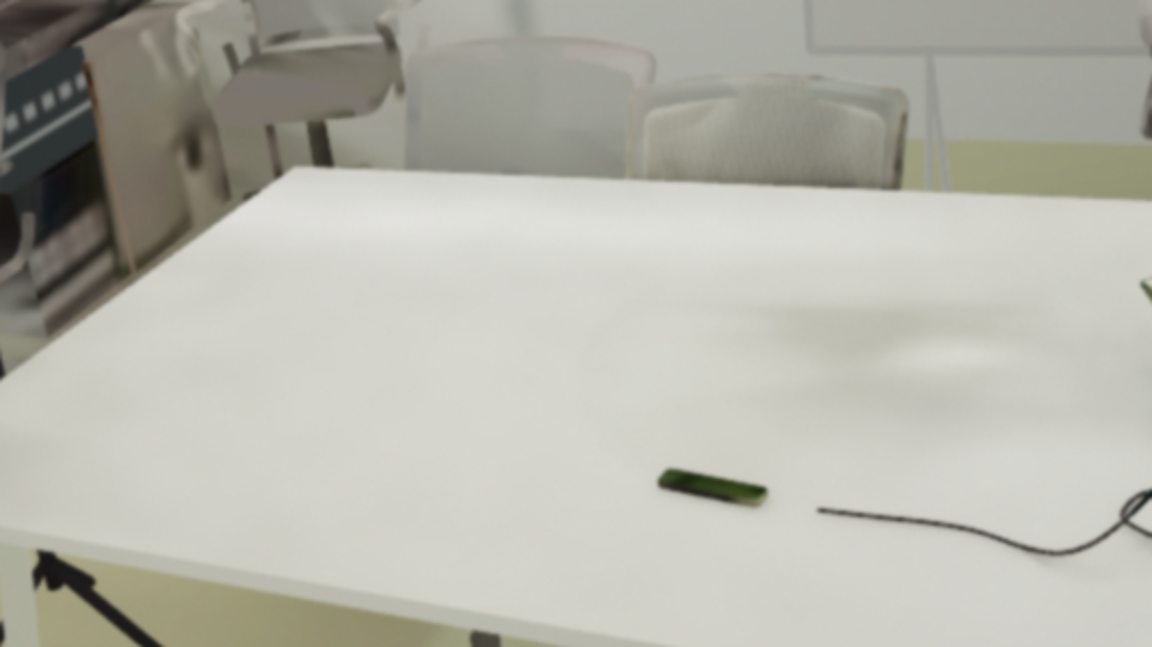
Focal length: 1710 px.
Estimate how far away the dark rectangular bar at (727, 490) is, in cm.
202.7
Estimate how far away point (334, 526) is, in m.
2.041
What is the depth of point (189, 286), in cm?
275.6
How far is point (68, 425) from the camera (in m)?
2.386
